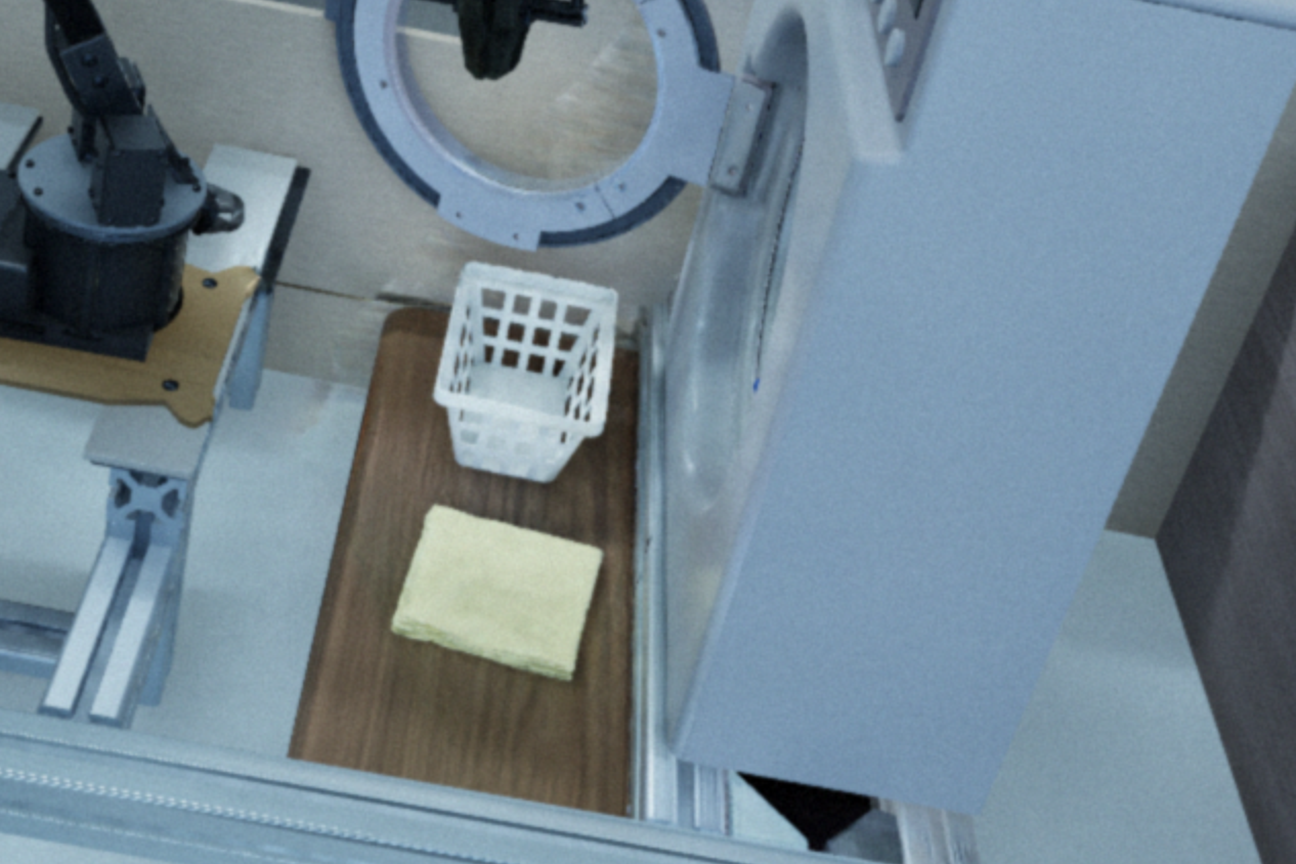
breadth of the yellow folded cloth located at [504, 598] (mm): 101
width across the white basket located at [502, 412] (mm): 103
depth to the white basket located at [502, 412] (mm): 1137
